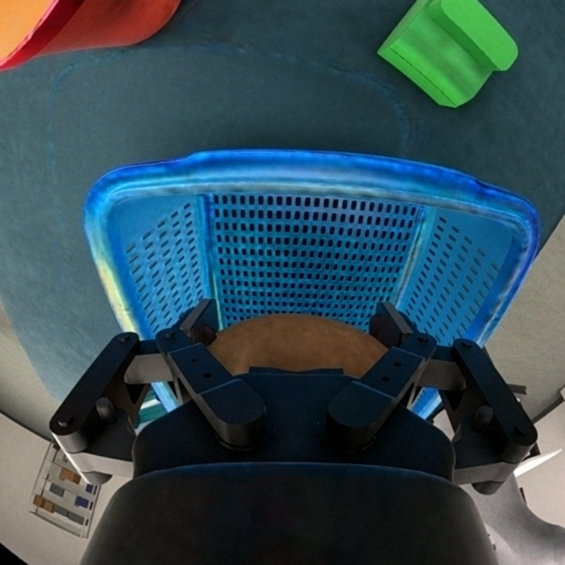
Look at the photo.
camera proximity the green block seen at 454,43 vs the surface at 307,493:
The surface at 307,493.
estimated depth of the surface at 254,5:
13 cm.
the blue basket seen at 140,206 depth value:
15 cm.
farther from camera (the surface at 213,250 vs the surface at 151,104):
The surface at 213,250.
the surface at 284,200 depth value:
22 cm.
